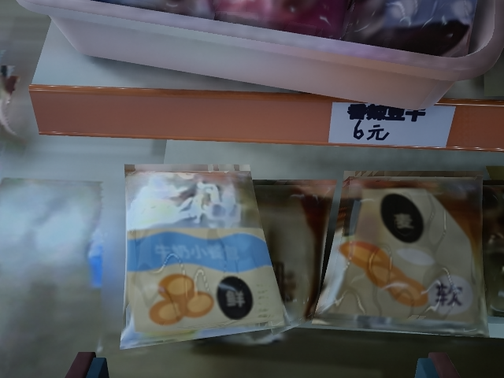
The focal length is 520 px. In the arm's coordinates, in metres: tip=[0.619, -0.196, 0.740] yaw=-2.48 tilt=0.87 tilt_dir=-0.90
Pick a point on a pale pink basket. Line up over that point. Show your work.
Pale pink basket: at (366, 75)
Going straight down, the gripper lands: below the image
Error right in the image: about 0.075 m
Error up in the image: about 0.202 m
Image right, in the arm's axes = (cos(yaw), sin(yaw)) = (cos(-2.48), sin(-2.48)) = (-0.789, -0.614)
Image up, in the arm's axes = (-sin(yaw), cos(yaw)) = (0.614, -0.789)
Move = error right * image right + error up * image up = 0.075 * (-0.789, -0.614) + 0.202 * (0.614, -0.789) = (0.065, -0.205) m
Goal = tip + move = (0.619, -0.196) + (0.065, -0.205) = (0.684, -0.401) m
Length of the move = sqrt(0.065^2 + (-0.205)^2) = 0.215 m
Lined up before the move (within 0.02 m)? 0.215 >= 0.02, so no
